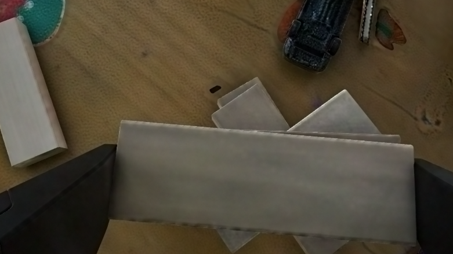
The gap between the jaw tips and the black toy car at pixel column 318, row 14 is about thirteen centimetres.
